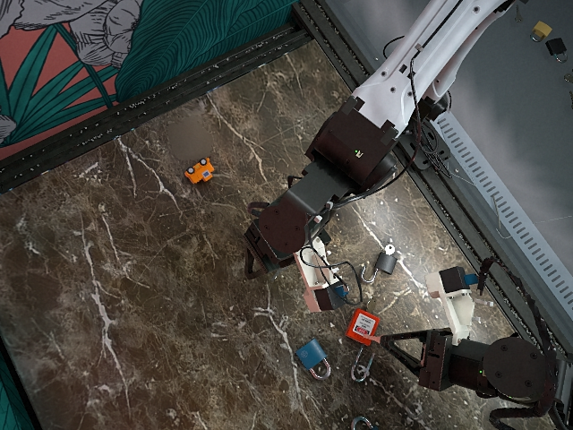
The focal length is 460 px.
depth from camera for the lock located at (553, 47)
89.0 centimetres
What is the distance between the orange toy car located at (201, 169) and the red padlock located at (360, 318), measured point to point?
35.4 centimetres
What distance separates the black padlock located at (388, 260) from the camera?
76.5 centimetres
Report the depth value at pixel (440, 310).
76.2 centimetres
